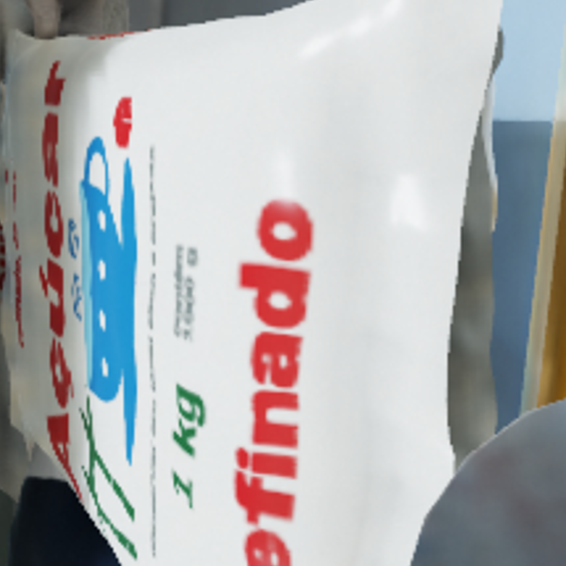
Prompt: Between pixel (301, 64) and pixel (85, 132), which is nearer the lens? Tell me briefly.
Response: Going with pixel (301, 64).

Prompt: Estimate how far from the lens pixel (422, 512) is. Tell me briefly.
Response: Roughly 5.7 inches from the viewpoint.

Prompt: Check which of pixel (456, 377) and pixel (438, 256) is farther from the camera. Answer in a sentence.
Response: Pixel (456, 377) is the more distant one.

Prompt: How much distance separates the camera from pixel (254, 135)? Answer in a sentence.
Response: Its depth is about 5.8 inches.

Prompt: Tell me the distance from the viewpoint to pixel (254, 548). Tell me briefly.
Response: Somewhere near 6.0 inches.

